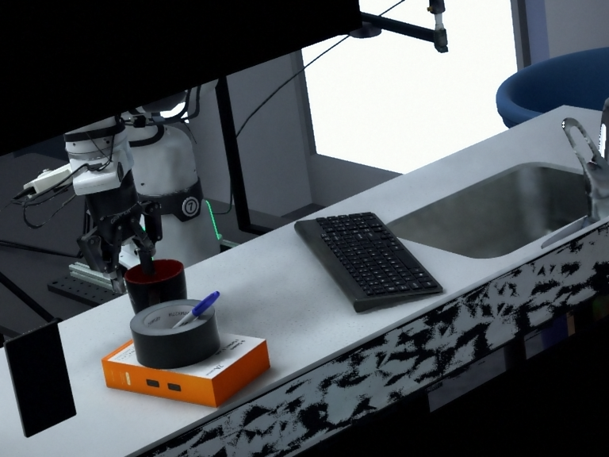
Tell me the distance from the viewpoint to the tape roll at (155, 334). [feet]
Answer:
7.2 feet
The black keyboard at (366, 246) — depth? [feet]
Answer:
8.5 feet
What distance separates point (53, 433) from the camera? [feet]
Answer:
7.2 feet
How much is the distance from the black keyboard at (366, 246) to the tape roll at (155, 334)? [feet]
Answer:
1.7 feet
